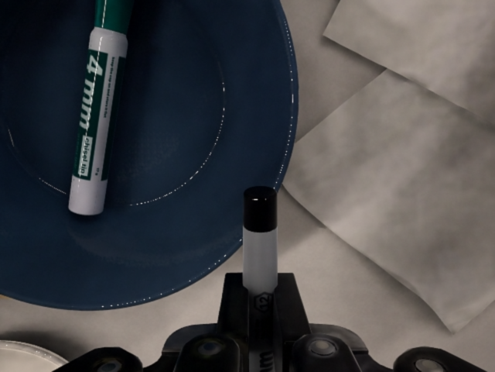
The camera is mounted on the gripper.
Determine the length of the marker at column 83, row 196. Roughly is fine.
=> Around 9 cm
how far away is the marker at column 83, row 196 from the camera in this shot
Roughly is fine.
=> Around 20 cm
